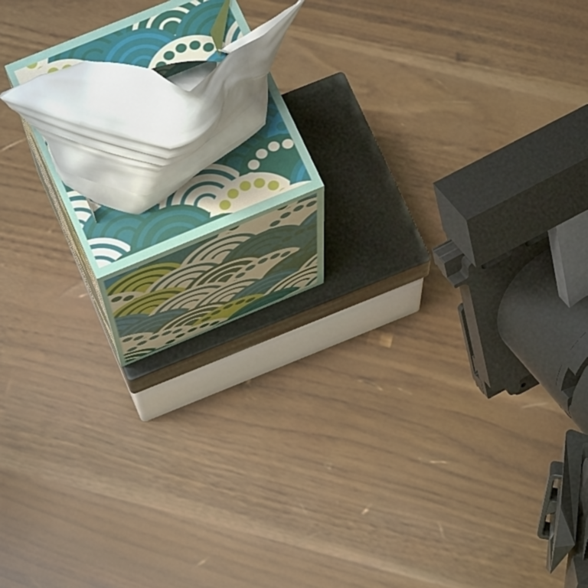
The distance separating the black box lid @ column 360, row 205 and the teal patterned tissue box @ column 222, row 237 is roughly 150 millimeters.
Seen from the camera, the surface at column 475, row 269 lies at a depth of 872 millimeters.
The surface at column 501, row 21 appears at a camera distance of 1248 millimeters.
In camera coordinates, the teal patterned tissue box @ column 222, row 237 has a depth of 991 millimeters.
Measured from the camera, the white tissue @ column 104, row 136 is 941 millimeters away.
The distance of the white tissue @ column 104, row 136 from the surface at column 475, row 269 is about 176 millimeters.
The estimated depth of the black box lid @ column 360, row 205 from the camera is 1124 millimeters.
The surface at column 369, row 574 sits 1145 millimeters from the camera.
